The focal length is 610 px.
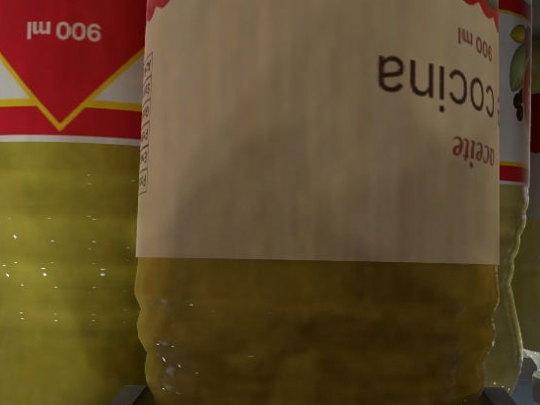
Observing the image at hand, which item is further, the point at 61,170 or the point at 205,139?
the point at 61,170

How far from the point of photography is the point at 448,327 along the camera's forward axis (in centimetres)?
10.4

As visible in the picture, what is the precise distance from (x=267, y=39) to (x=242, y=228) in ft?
0.104

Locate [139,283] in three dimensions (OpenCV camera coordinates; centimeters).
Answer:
(-2.5, 1.6, 12.0)

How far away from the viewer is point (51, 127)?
0.150 meters

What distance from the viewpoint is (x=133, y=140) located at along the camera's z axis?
153 millimetres

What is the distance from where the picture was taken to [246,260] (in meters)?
0.101

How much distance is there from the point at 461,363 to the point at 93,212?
0.093 meters

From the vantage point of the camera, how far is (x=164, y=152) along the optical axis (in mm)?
114

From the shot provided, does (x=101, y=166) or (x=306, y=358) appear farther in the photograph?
(x=101, y=166)

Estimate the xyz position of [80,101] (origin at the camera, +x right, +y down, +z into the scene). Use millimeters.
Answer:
(-45, -24, 150)

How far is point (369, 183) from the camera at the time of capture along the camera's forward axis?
99mm

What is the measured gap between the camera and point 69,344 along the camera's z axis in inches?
6.14

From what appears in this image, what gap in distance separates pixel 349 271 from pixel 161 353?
3.9cm

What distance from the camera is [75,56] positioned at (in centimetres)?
15.1

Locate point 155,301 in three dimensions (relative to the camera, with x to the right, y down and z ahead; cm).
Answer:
(-2.1, 1.8, 11.2)

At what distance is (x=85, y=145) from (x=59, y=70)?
0.019 metres

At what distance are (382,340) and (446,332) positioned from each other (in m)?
0.013

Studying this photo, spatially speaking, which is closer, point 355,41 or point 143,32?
point 355,41

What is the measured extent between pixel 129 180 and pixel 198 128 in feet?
0.169

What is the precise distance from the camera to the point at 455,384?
0.348 ft
